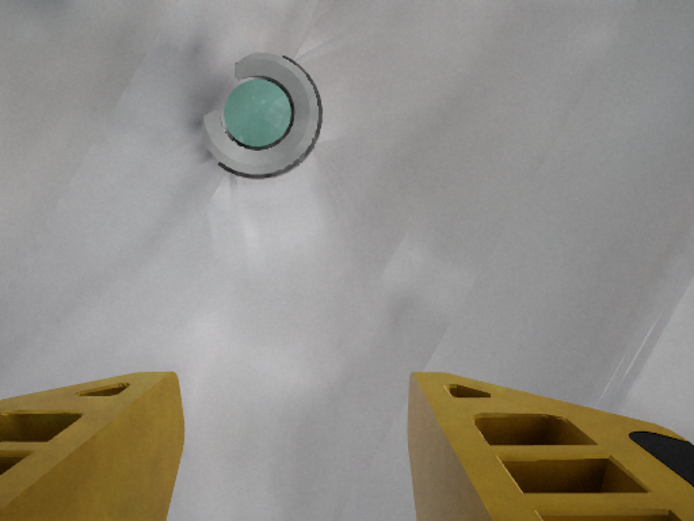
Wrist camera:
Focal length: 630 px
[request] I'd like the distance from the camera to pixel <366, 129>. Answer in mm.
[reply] Close to 313 millimeters.
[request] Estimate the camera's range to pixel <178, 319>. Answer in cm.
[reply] It's 31 centimeters away.
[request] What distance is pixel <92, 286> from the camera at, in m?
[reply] Looks like 0.30 meters.
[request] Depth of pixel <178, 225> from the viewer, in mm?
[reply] It's 308 millimeters away.
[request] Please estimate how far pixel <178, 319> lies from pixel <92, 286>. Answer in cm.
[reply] ~4 centimeters
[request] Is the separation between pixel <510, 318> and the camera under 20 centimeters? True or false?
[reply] false
